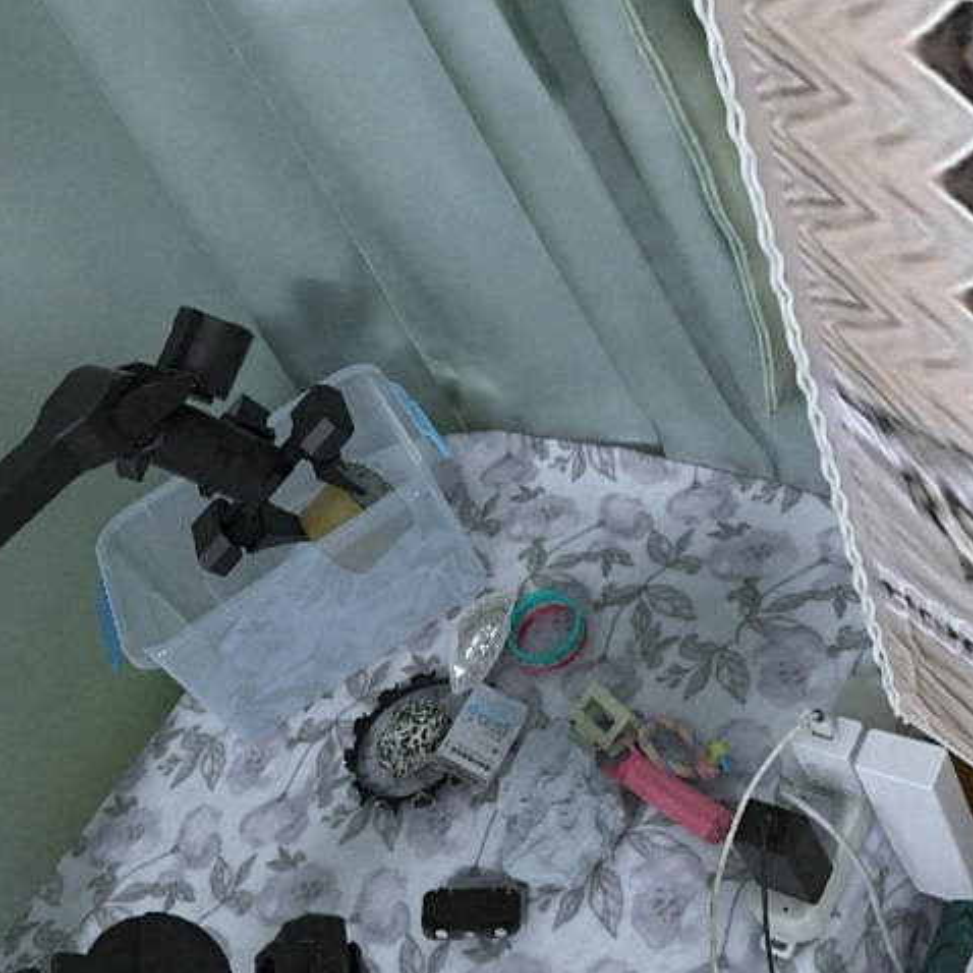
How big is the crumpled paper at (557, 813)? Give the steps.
Real size ≈ 10.6 cm
Edges: (519, 881), (592, 752)
Apparent size = √((592 − 519)² + (881 − 752)²) = 148 px
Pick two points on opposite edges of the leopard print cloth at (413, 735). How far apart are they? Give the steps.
Real size ≈ 7.1 cm
Edges: (390, 775), (434, 700)
Apparent size = √((434 − 390)² + (775 − 700)²) = 87 px
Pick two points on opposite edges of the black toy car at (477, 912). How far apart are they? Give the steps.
Real size ≈ 7.2 cm
Edges: (421, 912), (521, 912)
Apparent size = 521 − 421 = 100 px
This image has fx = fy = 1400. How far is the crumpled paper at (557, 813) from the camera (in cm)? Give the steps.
Distance = focal length × real size / apparent size = 1400 × 10.6 / 148 = 100.3 cm
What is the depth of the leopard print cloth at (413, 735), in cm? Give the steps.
Distance = focal length × real size / apparent size = 1400 × 7.1 / 87 = 114.3 cm
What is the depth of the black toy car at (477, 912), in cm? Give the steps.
Distance = focal length × real size / apparent size = 1400 × 7.2 / 100 = 100.8 cm
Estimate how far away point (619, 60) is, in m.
0.853
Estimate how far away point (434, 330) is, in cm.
129.7
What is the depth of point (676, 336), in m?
1.098
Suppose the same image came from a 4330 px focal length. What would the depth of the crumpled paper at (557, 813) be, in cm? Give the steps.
Distance = focal length × real size / apparent size = 4330 × 10.6 / 148 = 310.1 cm
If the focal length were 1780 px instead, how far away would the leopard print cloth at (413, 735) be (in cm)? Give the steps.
Distance = focal length × real size / apparent size = 1780 × 7.1 / 87 = 145.3 cm
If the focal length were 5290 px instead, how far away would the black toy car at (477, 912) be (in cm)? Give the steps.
Distance = focal length × real size / apparent size = 5290 × 7.2 / 100 = 380.9 cm
